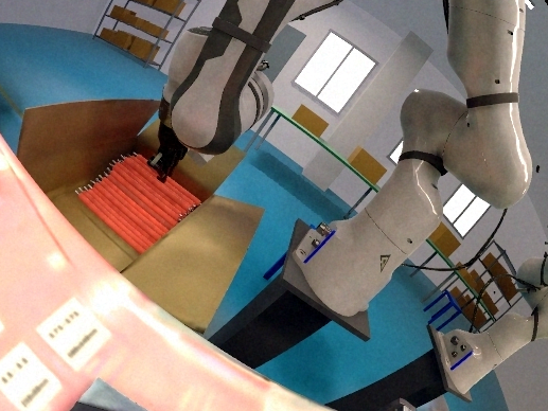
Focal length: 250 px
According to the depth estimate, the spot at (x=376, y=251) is 34 centimetres from the camera.
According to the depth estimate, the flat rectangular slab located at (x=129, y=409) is 11 centimetres from the camera.
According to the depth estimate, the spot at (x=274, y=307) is 46 centimetres from the camera.
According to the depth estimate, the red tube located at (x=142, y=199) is 54 centimetres from the camera.
